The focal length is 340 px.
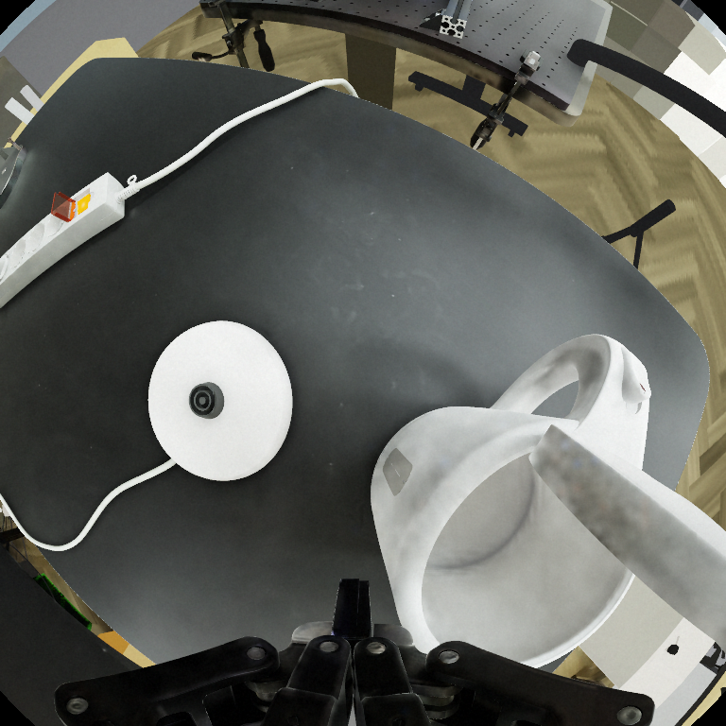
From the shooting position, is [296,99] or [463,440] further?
[296,99]

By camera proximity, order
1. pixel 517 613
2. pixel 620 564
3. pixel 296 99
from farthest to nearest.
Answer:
pixel 296 99
pixel 517 613
pixel 620 564

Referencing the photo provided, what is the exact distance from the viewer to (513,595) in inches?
6.45

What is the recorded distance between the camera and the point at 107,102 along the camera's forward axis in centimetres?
31.9

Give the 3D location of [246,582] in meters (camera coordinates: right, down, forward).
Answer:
(-0.107, 0.201, 0.250)

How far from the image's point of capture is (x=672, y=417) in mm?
261

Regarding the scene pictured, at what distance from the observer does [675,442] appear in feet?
0.847

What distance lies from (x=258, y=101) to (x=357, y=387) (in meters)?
0.355

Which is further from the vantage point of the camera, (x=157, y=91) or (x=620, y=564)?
(x=157, y=91)

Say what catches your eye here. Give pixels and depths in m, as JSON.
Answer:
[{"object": "white electric kettle", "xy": [572, 500], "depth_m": 0.055}, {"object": "white power strip", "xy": [68, 230], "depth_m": 0.253}, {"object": "white kettle power cord", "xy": [94, 516], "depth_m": 0.249}, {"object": "power strip cable", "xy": [198, 148], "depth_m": 0.281}]

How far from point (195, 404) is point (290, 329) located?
0.325 ft

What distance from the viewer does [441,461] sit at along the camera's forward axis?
0.126 meters

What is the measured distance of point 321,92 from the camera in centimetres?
30.5

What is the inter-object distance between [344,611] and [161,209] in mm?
380

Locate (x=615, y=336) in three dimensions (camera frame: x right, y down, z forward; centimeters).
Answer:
(25.4, -2.7, 27.2)

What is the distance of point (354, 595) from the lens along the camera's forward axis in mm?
96

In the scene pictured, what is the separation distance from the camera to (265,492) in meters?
0.260

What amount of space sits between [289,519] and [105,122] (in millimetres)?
602
